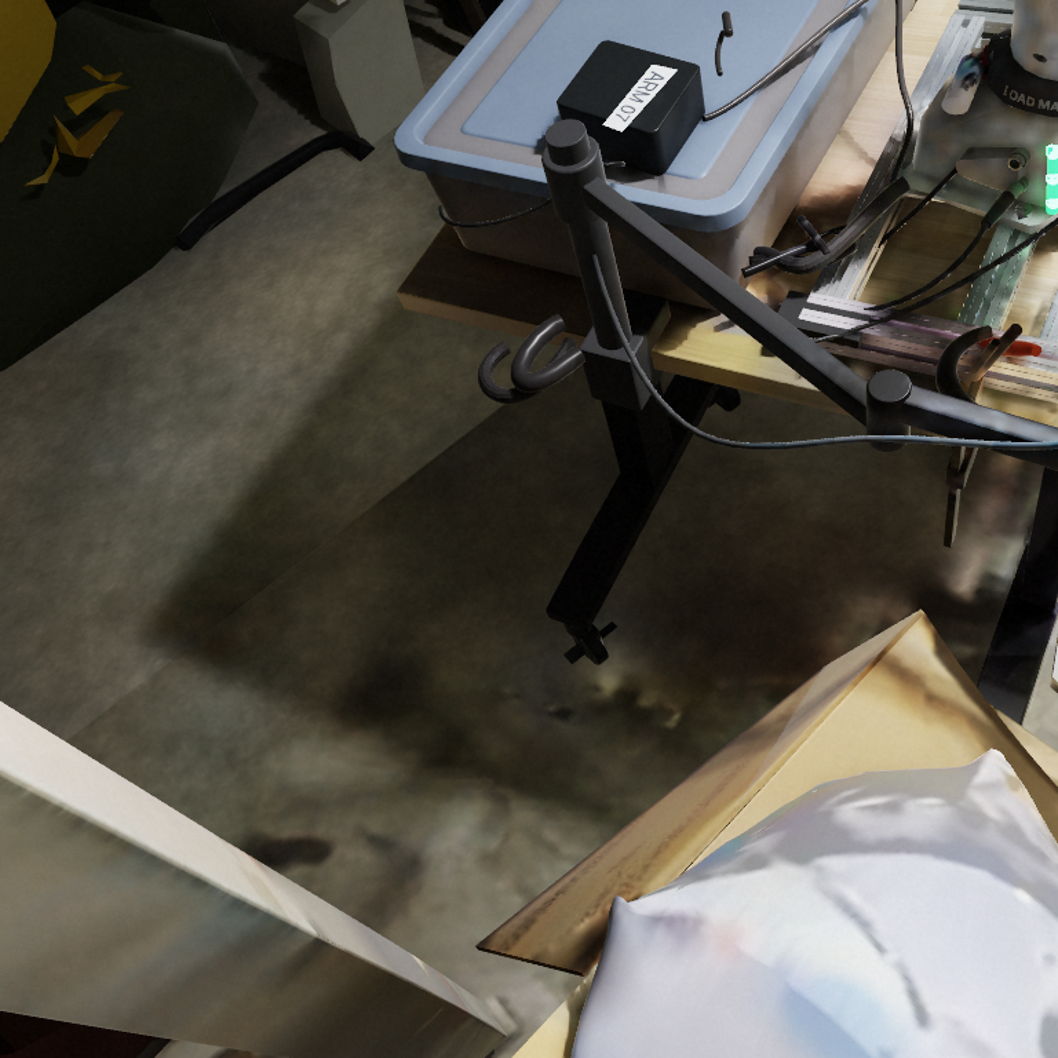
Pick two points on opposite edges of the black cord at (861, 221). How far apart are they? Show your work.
Real size ≈ 13.8 cm
Endpoints: (788, 272), (910, 188)
Size in pixels = √((910 − 788)² + (272 − 188)²) = 148 px
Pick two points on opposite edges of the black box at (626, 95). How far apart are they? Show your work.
Real size ≈ 12.8 cm
Endpoints: (582, 66), (688, 137)
Size in pixels = √((688 − 582)² + (137 − 66)²) = 128 px
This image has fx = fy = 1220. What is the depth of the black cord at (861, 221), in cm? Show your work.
Distance = focal length × real size ÷ size in pixels = 1220 × 13.8 ÷ 148 = 113.8 cm
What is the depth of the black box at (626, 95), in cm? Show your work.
Distance = focal length × real size ÷ size in pixels = 1220 × 12.8 ÷ 128 = 122.0 cm
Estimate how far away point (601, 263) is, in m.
1.105
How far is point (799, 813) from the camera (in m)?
0.795
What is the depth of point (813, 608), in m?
1.949
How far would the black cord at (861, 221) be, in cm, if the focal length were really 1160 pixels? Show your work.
Distance = focal length × real size ÷ size in pixels = 1160 × 13.8 ÷ 148 = 108.2 cm
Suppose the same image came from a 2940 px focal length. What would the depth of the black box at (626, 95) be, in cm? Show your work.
Distance = focal length × real size ÷ size in pixels = 2940 × 12.8 ÷ 128 = 294.0 cm
